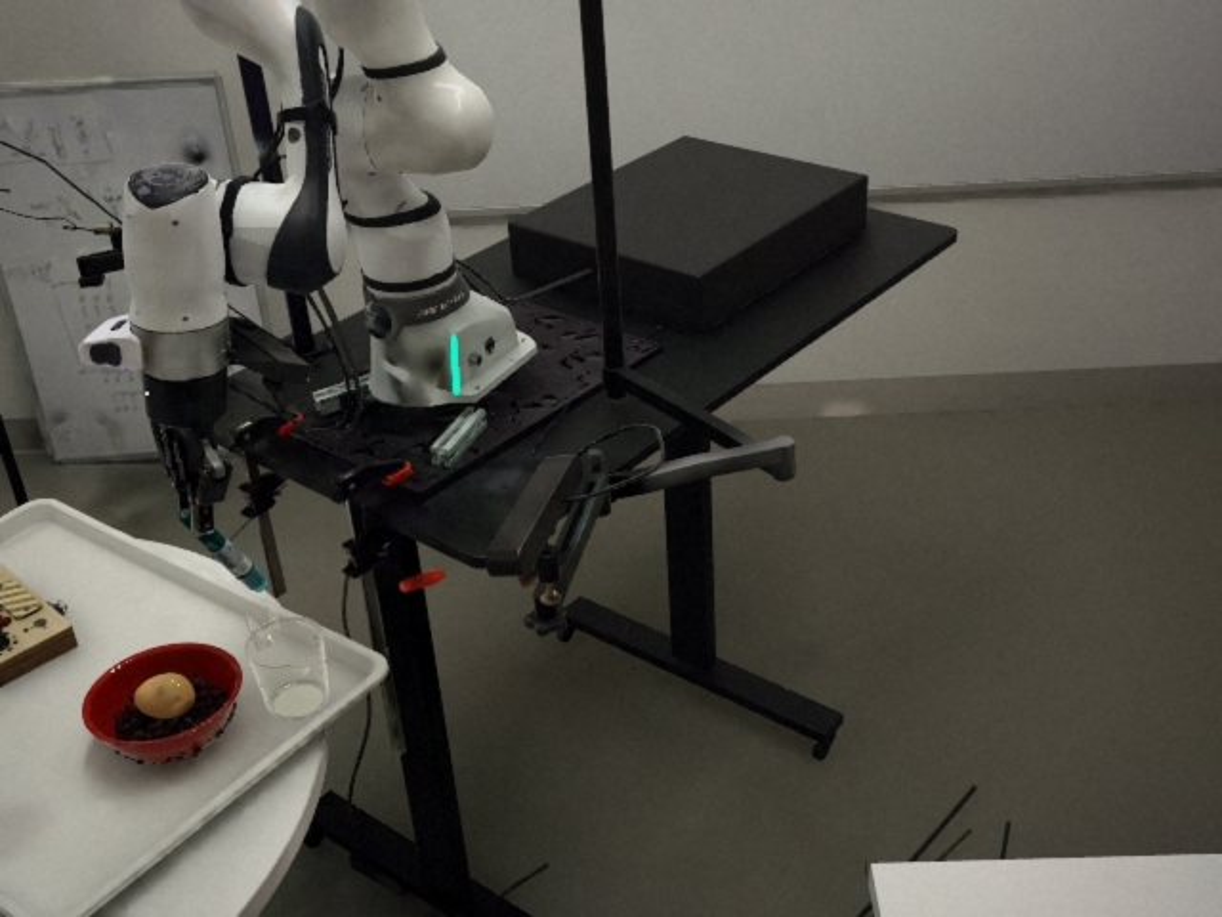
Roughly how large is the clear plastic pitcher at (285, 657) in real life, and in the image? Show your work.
Physical span ≈ 11.0 cm
Edges: (282, 617), (291, 719)
Apparent span = √((291 - 282)² + (719 - 617)²) = 102 px
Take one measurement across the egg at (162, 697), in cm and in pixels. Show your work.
Physical span ≈ 5.7 cm
Edges: (139, 709), (190, 684)
Apparent span = √((190 - 139)² + (709 - 684)²) = 57 px
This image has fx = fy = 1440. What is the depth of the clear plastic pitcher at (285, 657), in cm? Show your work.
Depth = focal length × physical span / apparent span = 1440 × 11.0 / 102 = 155.3 cm
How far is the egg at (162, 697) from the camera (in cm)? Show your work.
Depth = focal length × physical span / apparent span = 1440 × 5.7 / 57 = 144.0 cm
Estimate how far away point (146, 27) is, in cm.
296.6
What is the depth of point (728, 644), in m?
2.741
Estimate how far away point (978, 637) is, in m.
2.717
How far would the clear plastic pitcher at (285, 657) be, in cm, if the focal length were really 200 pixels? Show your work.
Depth = focal length × physical span / apparent span = 200 × 11.0 / 102 = 21.6 cm
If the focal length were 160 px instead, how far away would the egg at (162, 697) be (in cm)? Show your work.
Depth = focal length × physical span / apparent span = 160 × 5.7 / 57 = 16.0 cm
